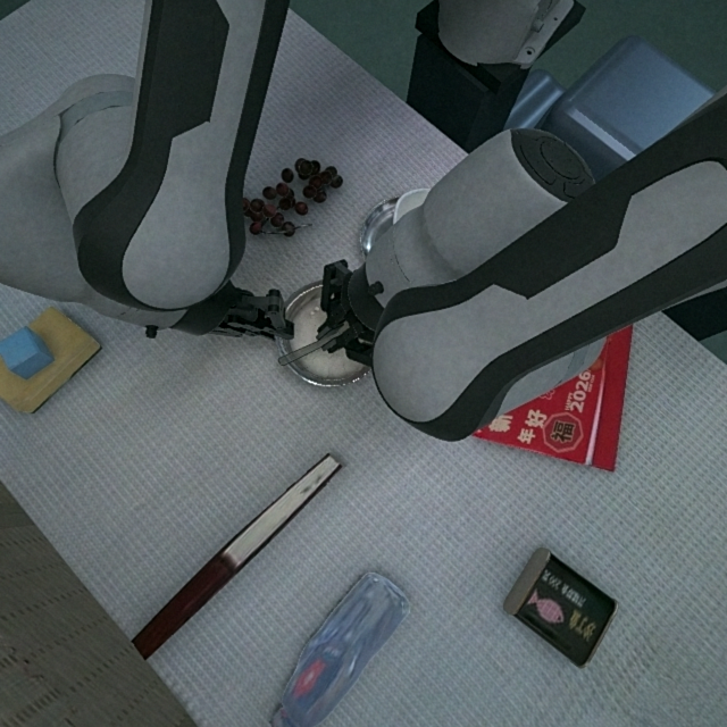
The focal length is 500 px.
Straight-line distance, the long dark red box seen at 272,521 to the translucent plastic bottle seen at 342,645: 14.5 centimeters.
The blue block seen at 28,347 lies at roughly 55.6 centimeters from the camera.
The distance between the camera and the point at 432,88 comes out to 82.7 centimeters.
